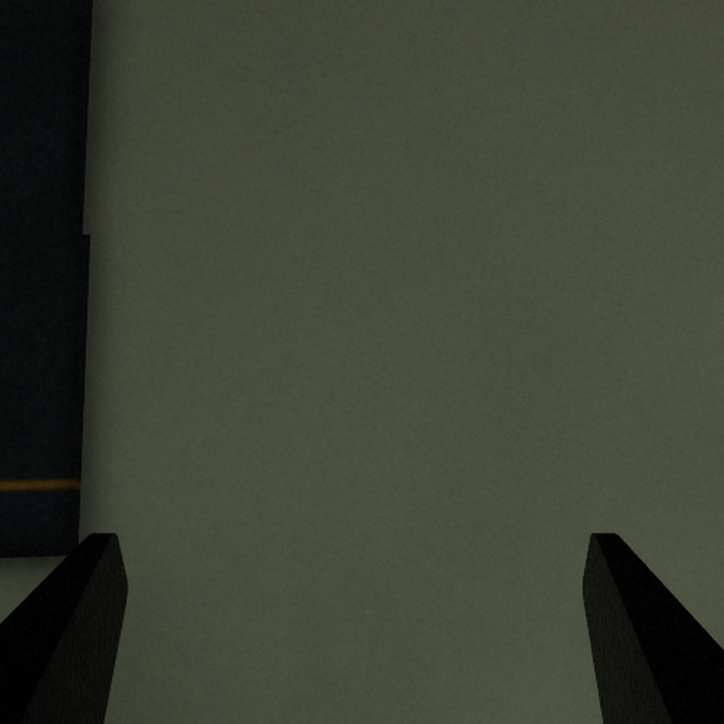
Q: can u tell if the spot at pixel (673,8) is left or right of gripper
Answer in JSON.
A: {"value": "right"}
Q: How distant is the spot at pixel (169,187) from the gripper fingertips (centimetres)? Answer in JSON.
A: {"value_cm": 20.4}
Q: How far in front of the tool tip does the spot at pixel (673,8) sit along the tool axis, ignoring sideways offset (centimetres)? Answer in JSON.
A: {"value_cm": 24.7}
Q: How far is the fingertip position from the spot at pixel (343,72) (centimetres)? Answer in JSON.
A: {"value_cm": 22.7}
